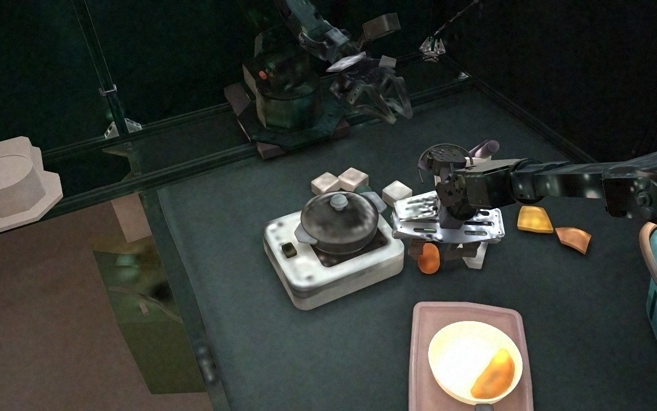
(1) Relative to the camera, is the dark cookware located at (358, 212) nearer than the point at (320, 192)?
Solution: yes
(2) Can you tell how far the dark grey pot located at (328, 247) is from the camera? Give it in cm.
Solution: 80.2 cm
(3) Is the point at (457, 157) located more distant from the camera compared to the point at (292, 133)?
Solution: no
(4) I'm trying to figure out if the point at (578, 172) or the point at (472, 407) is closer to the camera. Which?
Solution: the point at (578, 172)
